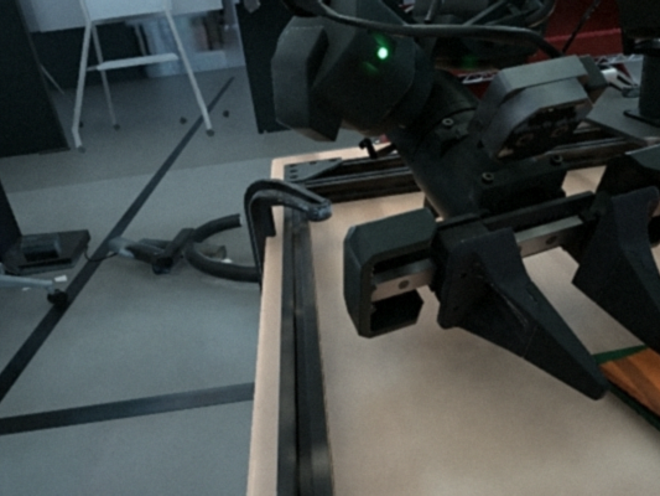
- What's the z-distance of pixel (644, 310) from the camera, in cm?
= 23.2
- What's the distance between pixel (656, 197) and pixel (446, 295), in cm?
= 10.8
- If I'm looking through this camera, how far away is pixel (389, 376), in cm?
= 26.9
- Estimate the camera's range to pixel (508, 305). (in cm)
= 23.9
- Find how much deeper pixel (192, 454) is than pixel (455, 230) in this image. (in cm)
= 107.5
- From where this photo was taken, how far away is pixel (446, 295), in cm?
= 24.4
